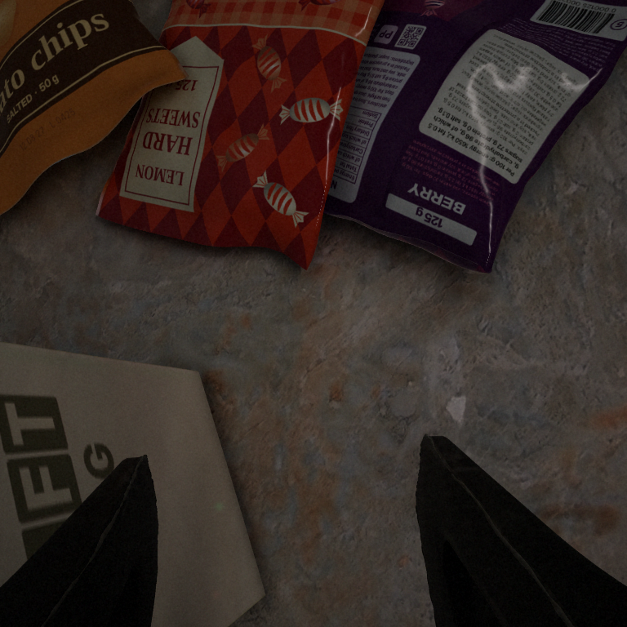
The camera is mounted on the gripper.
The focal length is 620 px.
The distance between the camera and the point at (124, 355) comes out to 328 millimeters.
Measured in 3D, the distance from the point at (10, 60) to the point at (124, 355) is 172 millimeters.
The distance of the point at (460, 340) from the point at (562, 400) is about 50 millimeters.
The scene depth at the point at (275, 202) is 294 millimeters.
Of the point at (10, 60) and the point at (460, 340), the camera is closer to the point at (460, 340).
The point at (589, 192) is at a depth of 281 millimeters.
